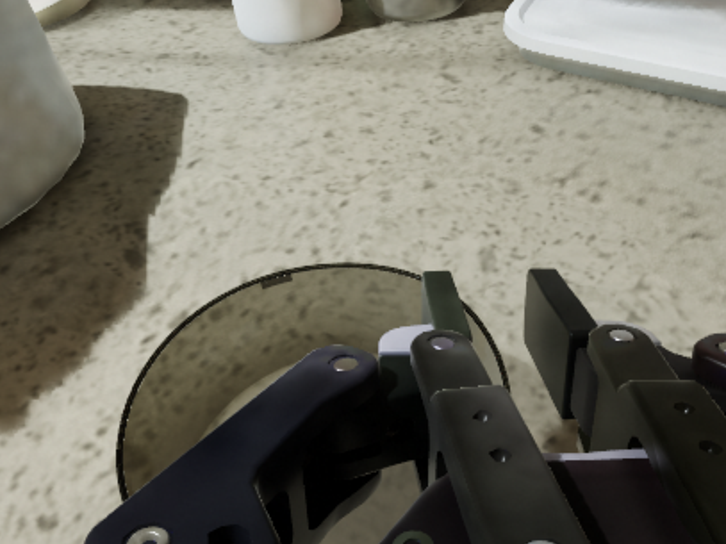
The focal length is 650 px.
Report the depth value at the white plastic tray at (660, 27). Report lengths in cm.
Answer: 35.6
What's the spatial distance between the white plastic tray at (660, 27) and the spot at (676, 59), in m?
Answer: 0.041
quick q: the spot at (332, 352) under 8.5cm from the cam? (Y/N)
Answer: N
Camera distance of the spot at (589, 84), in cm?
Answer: 35.8
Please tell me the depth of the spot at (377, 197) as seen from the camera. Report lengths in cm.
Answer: 30.4
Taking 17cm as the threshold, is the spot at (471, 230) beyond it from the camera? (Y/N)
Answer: Y
